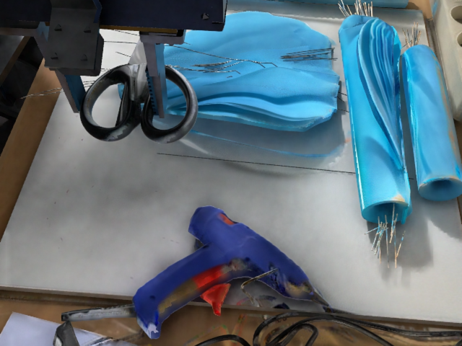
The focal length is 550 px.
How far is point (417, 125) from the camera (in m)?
0.511
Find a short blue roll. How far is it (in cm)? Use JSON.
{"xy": [434, 132], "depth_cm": 49.5}
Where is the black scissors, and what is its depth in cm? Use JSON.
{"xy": [132, 72], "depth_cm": 41.5}
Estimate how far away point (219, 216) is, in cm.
45.5
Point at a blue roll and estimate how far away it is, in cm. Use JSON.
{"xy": [381, 138], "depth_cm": 48.6}
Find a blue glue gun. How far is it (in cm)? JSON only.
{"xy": [218, 257], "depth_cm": 43.4}
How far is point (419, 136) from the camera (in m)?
0.502
